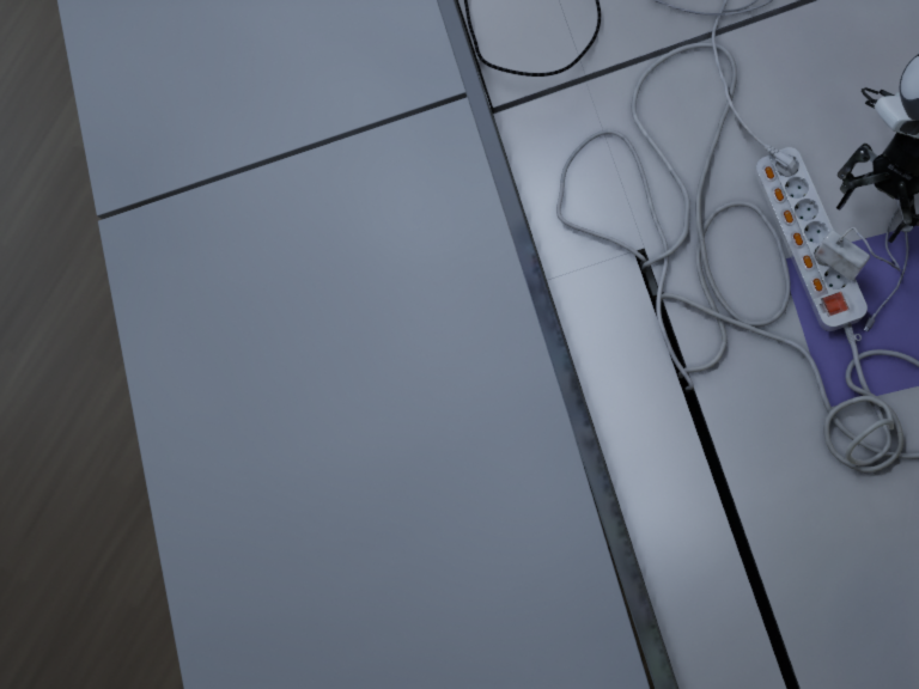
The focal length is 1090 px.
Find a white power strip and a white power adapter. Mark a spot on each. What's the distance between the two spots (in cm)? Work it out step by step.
White power strip: pixel (798, 206), depth ≈ 181.9 cm
White power adapter: pixel (852, 258), depth ≈ 168.9 cm
Difference in the image plane ≈ 10.8 cm
Depth difference = 181.9 - 168.9 = 13.0 cm
Total distance = √(difference in the image plane² + depth difference²) = √(10.8² + 13.0²) = 16.9 cm
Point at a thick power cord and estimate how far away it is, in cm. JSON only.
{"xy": [703, 249], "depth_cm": 183.7}
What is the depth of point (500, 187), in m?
1.523
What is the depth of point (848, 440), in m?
1.741
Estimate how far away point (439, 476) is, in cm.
185.0
